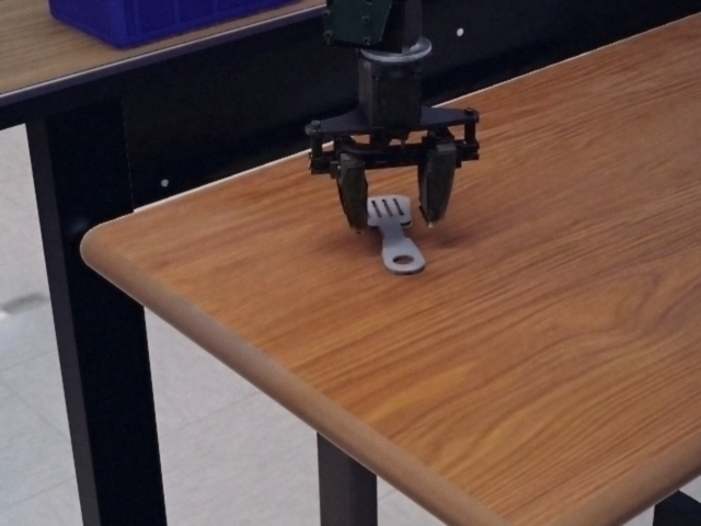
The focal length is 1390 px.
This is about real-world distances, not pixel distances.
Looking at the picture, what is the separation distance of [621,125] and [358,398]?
0.386 m

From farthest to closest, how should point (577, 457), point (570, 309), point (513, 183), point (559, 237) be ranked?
point (513, 183) > point (559, 237) > point (570, 309) > point (577, 457)

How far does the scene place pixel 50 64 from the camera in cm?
84.8

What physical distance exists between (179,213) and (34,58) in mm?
130

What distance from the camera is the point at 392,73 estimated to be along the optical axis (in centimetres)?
77.3

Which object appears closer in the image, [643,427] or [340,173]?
[643,427]

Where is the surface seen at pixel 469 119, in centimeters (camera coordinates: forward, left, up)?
(80.0, -6.8, 8.2)

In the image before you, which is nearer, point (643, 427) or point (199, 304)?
point (643, 427)

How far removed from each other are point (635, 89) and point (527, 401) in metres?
0.429

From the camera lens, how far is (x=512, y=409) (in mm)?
684

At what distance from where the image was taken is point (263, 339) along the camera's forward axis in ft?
2.449

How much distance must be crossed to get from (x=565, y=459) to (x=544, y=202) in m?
0.271

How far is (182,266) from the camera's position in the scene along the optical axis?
0.819 meters

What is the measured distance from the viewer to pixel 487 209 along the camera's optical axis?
87.6 cm

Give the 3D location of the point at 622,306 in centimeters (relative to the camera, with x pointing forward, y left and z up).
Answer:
(76.9, -15.0, -2.4)

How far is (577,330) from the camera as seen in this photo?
29.43 inches

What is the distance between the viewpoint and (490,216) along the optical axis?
0.868 metres
